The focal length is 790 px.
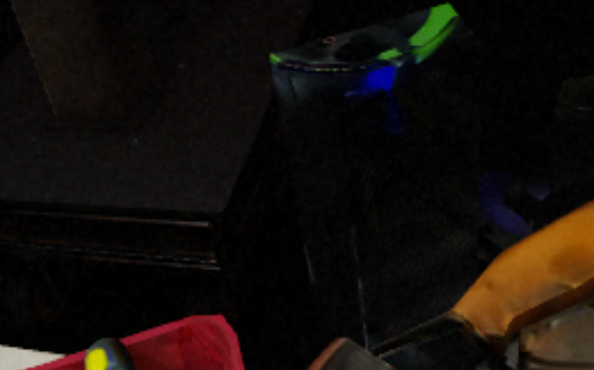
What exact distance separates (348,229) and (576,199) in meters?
0.250

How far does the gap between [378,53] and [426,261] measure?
0.284 meters

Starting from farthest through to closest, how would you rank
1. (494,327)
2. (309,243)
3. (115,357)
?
1. (309,243)
2. (494,327)
3. (115,357)

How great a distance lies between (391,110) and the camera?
0.834 meters

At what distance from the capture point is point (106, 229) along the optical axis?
1287mm

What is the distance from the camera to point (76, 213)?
115.3cm

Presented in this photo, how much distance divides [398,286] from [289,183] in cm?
76.1

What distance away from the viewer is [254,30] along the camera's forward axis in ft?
4.784

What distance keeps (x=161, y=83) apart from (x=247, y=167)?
26.8cm

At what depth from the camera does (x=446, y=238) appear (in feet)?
3.265

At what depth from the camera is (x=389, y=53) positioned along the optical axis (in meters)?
0.859

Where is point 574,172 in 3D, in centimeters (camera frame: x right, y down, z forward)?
(32.6, -1.4, 96.3)

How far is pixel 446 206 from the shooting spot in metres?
0.961

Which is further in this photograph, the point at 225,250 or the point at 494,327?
the point at 225,250

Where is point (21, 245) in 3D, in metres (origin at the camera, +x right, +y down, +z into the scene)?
(-0.440, 0.096, 1.237)

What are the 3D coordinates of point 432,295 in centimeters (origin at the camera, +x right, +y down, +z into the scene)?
(17.8, 14.6, 104.9)

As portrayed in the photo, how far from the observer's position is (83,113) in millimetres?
1274

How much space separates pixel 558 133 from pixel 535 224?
171 millimetres

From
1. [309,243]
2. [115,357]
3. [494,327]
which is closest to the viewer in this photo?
[115,357]

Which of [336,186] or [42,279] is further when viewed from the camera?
[42,279]

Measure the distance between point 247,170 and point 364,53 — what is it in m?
0.365

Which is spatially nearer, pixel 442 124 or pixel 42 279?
pixel 442 124

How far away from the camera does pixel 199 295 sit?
1.300 m
